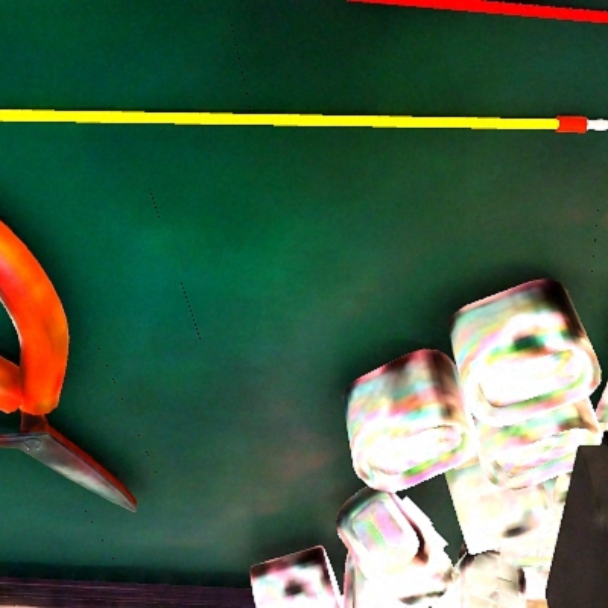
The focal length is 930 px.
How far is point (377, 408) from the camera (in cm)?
22.1
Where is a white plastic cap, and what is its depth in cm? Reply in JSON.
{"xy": [406, 406], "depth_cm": 21.7}
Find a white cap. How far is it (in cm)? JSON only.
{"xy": [376, 520], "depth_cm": 25.8}
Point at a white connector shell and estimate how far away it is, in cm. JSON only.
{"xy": [497, 356], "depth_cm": 20.2}
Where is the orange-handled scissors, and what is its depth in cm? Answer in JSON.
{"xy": [32, 306], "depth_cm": 19.0}
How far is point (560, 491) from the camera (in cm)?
25.2
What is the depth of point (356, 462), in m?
0.218
